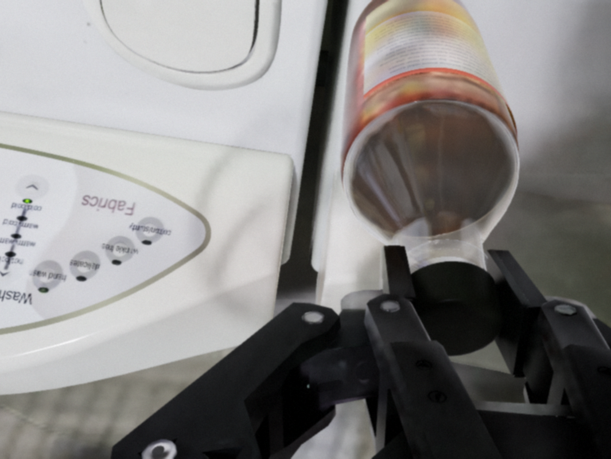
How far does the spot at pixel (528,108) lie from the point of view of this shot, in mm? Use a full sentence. From the viewpoint of this photo, the spot at pixel (528,108) is 366 mm away.
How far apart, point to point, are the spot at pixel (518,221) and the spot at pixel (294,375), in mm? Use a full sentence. Measured point to point, the spot at pixel (518,221) and the spot at pixel (294,375) are 328 mm apart.
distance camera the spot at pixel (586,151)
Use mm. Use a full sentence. In this image, the depth of the spot at pixel (586,151) is roughly 384 mm.
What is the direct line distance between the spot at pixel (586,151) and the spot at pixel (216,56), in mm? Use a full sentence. The Euclidean distance from the spot at pixel (586,151) to the spot at pixel (216,56) measures 270 mm.
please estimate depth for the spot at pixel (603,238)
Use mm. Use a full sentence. The depth of the spot at pixel (603,238) is 400 mm.
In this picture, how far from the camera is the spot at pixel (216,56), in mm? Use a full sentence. From the look of it, the spot at pixel (216,56) is 341 mm from the camera.
